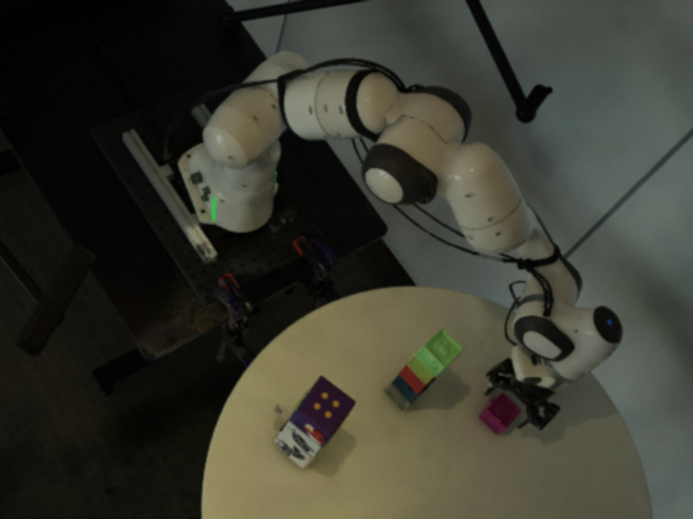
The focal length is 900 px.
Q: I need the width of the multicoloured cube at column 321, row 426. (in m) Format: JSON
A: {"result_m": 0.08}
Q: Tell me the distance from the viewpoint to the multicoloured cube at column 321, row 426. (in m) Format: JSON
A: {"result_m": 1.50}
